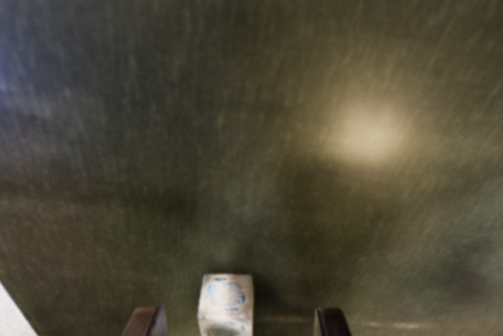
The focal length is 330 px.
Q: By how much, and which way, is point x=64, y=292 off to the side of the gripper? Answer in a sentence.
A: Measured sideways from the fingers, the position of point x=64, y=292 is 6.3 centimeters to the left.
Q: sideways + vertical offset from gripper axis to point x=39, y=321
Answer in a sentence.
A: Aligning the claw with point x=39, y=321 in the end effector's frame takes 8.0 centimeters to the left and 2.1 centimeters down.
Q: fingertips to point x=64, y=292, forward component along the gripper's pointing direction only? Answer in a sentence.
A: Along the tool axis, point x=64, y=292 sits beyond the tool tip by 1.9 centimeters.
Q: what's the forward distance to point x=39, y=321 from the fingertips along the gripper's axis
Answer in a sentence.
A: In the pointing direction, the distance still to close between the jaws and point x=39, y=321 is 2.4 centimeters.
